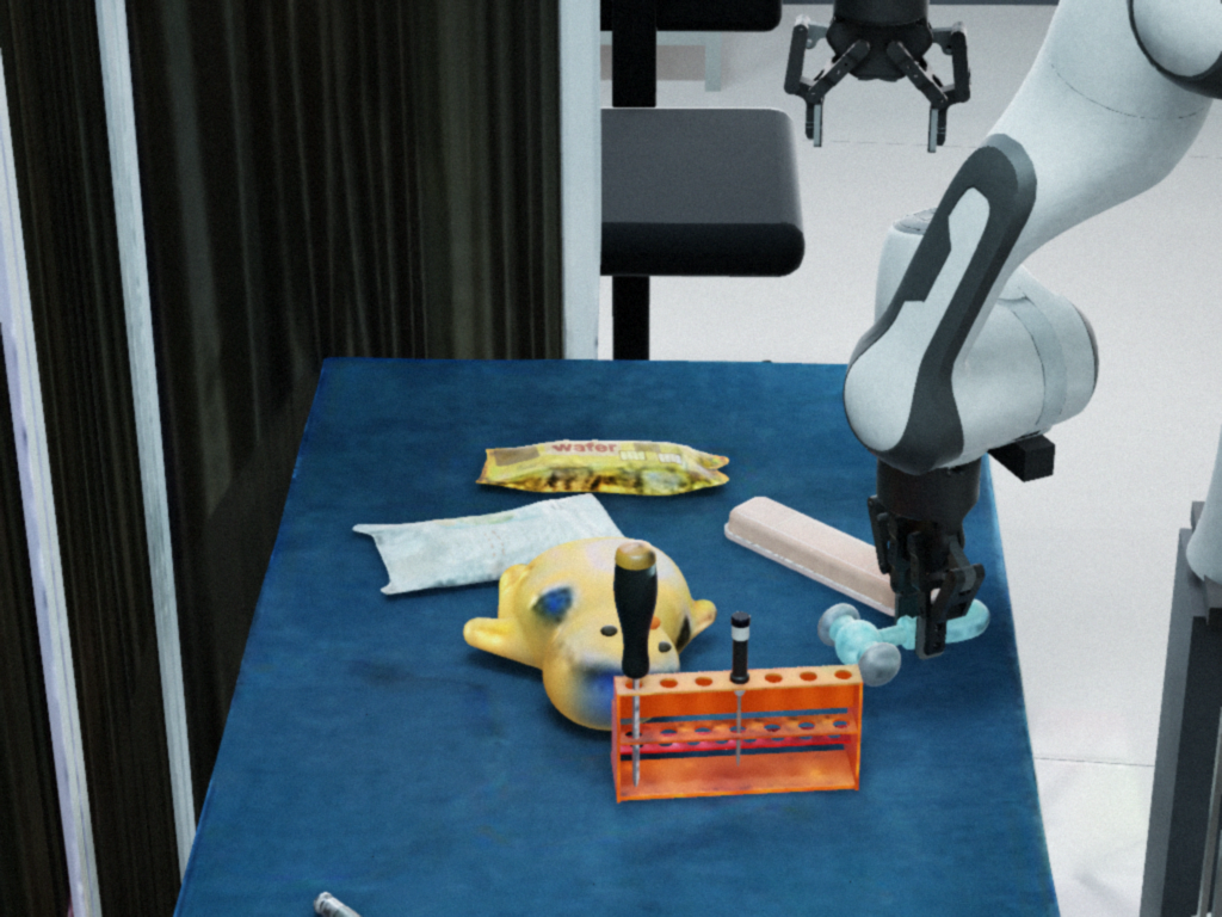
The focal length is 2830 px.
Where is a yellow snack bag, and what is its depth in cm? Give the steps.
Position in the image: (582, 467)
Edge pixels: (485, 463), (718, 470)
Apparent span = sqrt((718 - 485)^2 + (470 - 463)^2) = 233 px
Real span ≈ 20.0 cm
Depth = focal length * real span / apparent span = 2830 * 20.0 / 233 = 242.9 cm
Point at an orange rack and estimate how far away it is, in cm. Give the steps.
Position in the image: (806, 773)
Edge pixels: (612, 739), (861, 726)
Apparent span = sqrt((861 - 612)^2 + (739 - 726)^2) = 249 px
Real span ≈ 17.8 cm
Depth = focal length * real span / apparent span = 2830 * 17.8 / 249 = 202.3 cm
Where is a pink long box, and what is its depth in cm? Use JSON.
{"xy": [846, 554], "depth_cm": 226.9}
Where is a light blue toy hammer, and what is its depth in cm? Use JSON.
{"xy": [841, 631], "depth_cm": 209.4}
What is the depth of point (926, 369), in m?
1.83
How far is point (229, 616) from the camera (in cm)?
271.5
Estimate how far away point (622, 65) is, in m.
3.83
